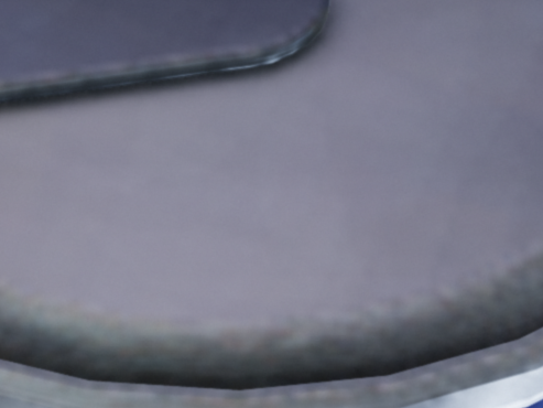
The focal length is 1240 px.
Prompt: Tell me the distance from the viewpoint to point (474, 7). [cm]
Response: 6.3

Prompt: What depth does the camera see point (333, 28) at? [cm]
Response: 6.2

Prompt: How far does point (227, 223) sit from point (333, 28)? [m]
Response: 0.014

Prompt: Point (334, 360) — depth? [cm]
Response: 4.9

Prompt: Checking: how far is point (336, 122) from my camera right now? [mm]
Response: 57

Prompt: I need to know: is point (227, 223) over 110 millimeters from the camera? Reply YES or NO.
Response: NO

